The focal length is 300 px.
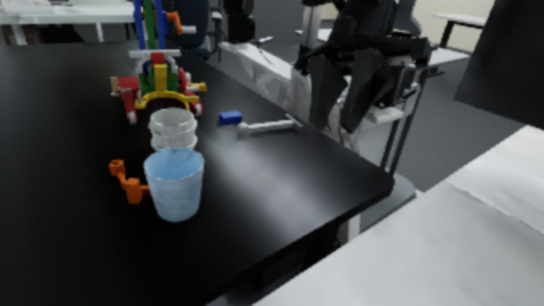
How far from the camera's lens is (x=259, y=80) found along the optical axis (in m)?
1.065

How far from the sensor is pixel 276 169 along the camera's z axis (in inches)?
21.50

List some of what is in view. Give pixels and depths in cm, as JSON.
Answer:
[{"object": "blue cup", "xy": [182, 185], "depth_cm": 37.5}, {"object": "mast", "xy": [162, 20], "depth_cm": 67.0}, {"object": "barrel-shaped container", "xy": [183, 120], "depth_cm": 56.2}]

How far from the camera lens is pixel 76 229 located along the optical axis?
0.393 m

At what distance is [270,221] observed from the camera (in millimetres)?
434

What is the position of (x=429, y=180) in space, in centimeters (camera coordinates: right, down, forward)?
(93.7, 15.5, 175.2)

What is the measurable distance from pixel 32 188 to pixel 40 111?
0.937 feet

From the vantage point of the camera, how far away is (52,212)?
414 mm

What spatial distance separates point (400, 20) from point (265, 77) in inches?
22.21

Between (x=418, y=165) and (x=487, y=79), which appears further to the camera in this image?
(x=418, y=165)

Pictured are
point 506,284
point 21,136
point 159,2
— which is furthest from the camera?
point 159,2

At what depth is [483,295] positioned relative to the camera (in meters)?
0.303

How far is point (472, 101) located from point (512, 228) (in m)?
0.194

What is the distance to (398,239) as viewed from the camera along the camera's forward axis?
35.7cm

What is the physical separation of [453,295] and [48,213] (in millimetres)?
498

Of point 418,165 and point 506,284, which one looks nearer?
point 506,284

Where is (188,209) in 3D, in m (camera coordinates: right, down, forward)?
(-0.111, 0.074, 0.408)

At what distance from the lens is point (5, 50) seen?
972 millimetres
